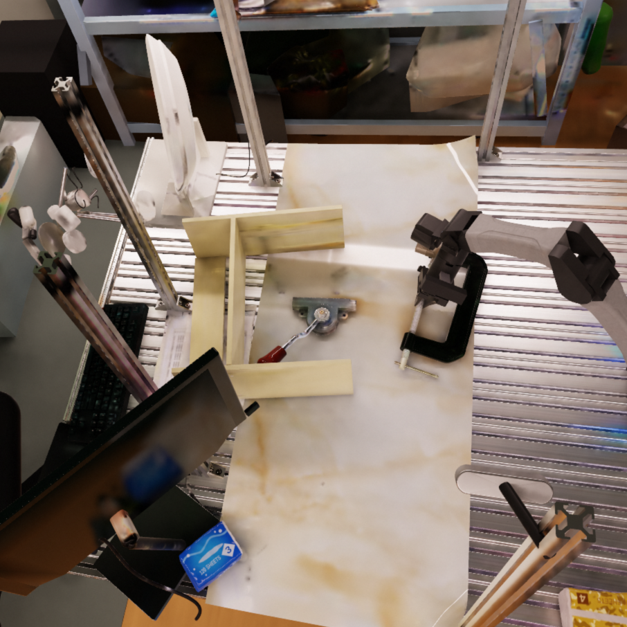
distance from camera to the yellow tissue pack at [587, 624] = 1.24 meters
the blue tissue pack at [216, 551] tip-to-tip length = 0.12 meters
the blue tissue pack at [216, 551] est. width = 0.08 meters
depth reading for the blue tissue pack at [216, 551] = 1.42 meters
